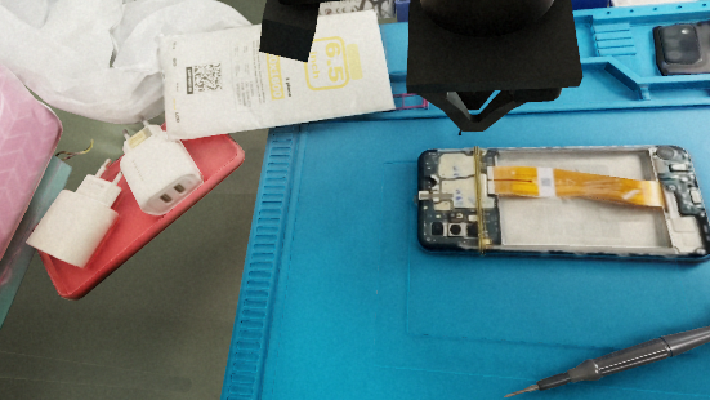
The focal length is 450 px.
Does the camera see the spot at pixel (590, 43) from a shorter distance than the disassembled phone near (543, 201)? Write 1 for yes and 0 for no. 0
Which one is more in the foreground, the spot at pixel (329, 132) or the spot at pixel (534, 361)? Looks like the spot at pixel (534, 361).
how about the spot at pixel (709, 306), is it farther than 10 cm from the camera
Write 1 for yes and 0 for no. 1
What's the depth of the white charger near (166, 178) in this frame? About 31.8 cm.
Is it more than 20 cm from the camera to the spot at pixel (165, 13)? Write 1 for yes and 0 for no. 1
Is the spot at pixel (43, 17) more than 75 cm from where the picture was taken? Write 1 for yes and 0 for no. 0
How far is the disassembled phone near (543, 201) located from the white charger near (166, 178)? ~25.8 cm
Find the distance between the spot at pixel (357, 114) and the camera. The spot at pixel (357, 114) sits about 33.7 cm away.
